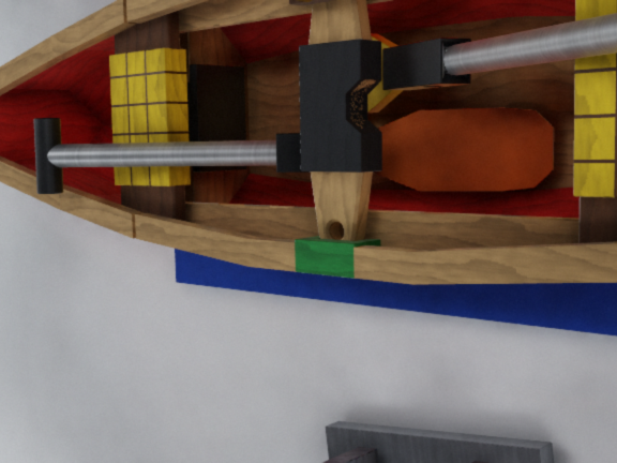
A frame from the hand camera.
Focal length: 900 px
Seen from the camera, the surface at [16, 357] lies at a depth of 48.2 cm.
The camera depth at the paddle at [487, 153] is 26.3 cm.
For the surface at [95, 228] versus the yoke at [348, 76], the deeper object is the surface at [95, 228].
Straight-line distance, the yoke at [348, 76] to the surface at [12, 86]: 16.6 cm.
From the camera's viewpoint, the closer of the surface at [374, 451] and the surface at [493, 215] is the surface at [493, 215].
Of the surface at [12, 86] and the surface at [81, 237], the lower depth value goes to the surface at [12, 86].
The distance from the camera to the surface at [382, 421] is 32.0 cm.
The paddle at [487, 153] lies at a distance from the surface at [95, 228] of about 22.2 cm.
